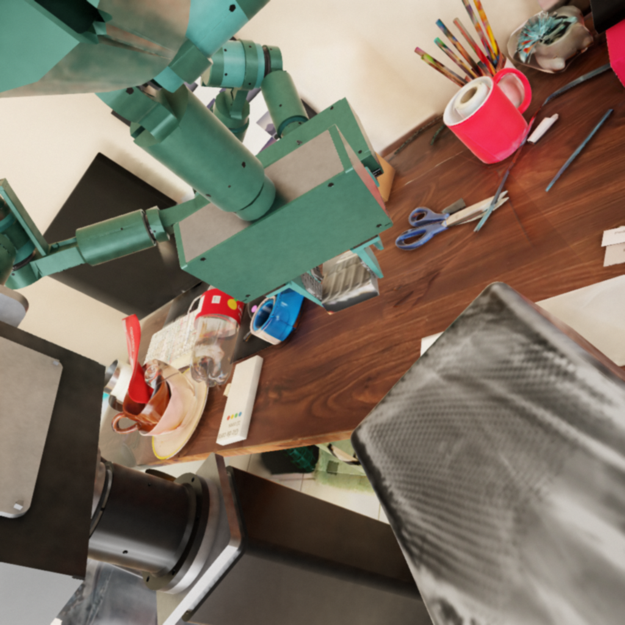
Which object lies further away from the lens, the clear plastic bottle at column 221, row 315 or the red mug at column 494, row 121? The clear plastic bottle
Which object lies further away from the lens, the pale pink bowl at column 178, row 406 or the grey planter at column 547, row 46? The pale pink bowl
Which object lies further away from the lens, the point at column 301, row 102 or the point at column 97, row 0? The point at column 301, row 102
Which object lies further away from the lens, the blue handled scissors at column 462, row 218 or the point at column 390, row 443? The blue handled scissors at column 462, row 218
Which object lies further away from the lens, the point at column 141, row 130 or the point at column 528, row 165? The point at column 528, row 165
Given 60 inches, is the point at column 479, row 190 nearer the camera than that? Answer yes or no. Yes
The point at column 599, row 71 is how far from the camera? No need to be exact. About 26 inches
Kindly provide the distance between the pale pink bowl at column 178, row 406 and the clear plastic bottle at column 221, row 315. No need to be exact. About 9 inches
